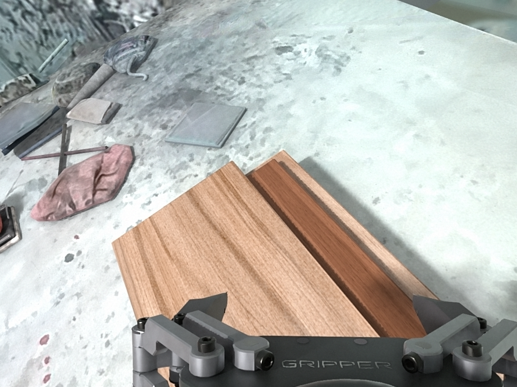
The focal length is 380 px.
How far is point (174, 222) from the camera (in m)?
0.452
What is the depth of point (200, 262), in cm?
40.4
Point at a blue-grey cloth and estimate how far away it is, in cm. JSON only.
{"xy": [134, 46], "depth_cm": 96.0}
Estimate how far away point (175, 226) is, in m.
0.447
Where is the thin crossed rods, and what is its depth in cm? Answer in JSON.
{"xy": [102, 148], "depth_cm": 75.2}
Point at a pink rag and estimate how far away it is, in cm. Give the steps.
Location: (82, 182)
Opposite edges: (30, 212), (131, 162)
Apparent size = sqrt((131 - 30)^2 + (212 - 162)^2) = 113 px
Real size ≈ 19.7 cm
Distance = focal length * real size / apparent size = 380 * 19.7 / 113 = 66.2 cm
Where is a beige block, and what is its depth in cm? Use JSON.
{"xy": [95, 109], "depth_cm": 84.6}
